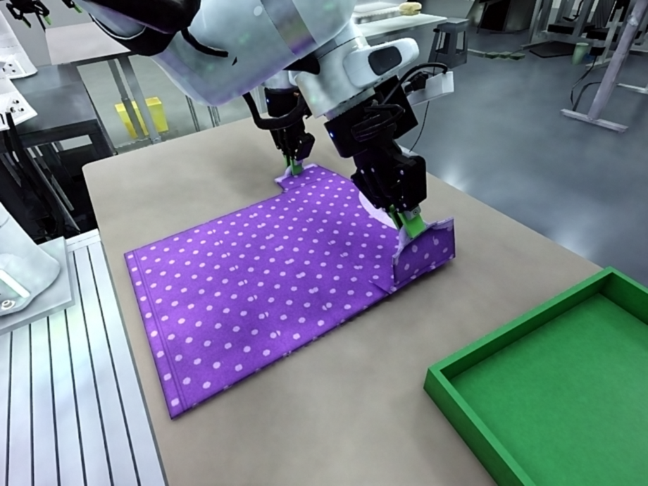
What's the distance from my viewpoint to pixel (287, 396) in mm?
=> 400 millimeters
Depth reading at pixel (39, 105) in mm?
=> 1631 millimeters
How far is pixel (408, 127) from where the picture was taken in mm?
=> 415 millimeters
Assess if pixel (532, 198) is at a larger distance from the camera than pixel (120, 303).
=> yep
How far off is pixel (194, 462) from pixel (39, 105) in mm?
=> 1917 millimeters
Which of pixel (194, 462) and pixel (289, 314) is at the greater distance from the camera?
=> pixel (289, 314)
Q: distance between pixel (287, 396) and pixel (120, 303) in mm?
=> 292 millimeters
